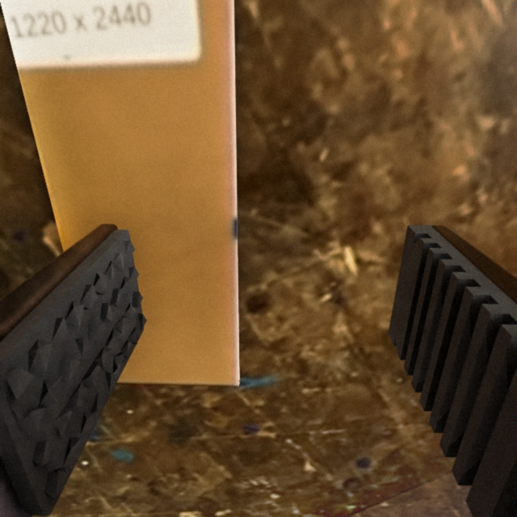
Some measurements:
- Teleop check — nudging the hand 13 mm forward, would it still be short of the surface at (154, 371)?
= Yep.
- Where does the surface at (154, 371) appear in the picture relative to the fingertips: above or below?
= Below.
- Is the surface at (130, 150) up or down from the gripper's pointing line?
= up
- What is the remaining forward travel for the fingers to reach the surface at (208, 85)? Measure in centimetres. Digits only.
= 3
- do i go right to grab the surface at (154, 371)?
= Nope.
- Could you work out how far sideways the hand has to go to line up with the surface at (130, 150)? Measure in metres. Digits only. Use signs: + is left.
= 0.03
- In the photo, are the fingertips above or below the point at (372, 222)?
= Below.
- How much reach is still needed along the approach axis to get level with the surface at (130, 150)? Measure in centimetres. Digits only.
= 3
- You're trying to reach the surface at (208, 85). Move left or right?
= left
